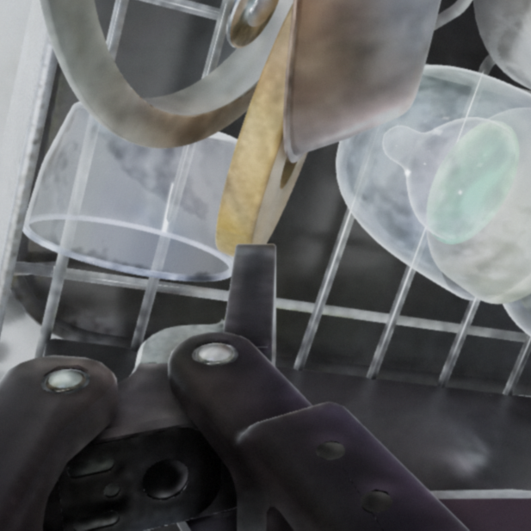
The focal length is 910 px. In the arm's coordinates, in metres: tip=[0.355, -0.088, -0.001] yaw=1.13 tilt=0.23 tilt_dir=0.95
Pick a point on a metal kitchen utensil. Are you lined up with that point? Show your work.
Metal kitchen utensil: at (375, 60)
Going straight down, the gripper lands at: (328, 145)
Gap right in the image ≈ 0.000 m
Gap up in the image ≈ 0.031 m
Image right, in the arm's axes = (cos(yaw), sin(yaw)) = (cos(1.13), sin(1.13)) = (0.427, 0.904)
Image up, in the arm's axes = (-sin(yaw), cos(yaw)) = (-0.904, 0.427)
Move = gap right × image right + gap up × image up = 0.000 × (0.427, 0.904) + 0.031 × (-0.904, 0.427) = (-0.028, 0.013) m
New position = tip + move = (0.355, -0.088) + (-0.028, 0.013) = (0.327, -0.075) m
Length of the move = √((-0.028)² + 0.013²) = 0.031 m
Lined up (within 0.02 m)? 0.031 ≥ 0.02, so no
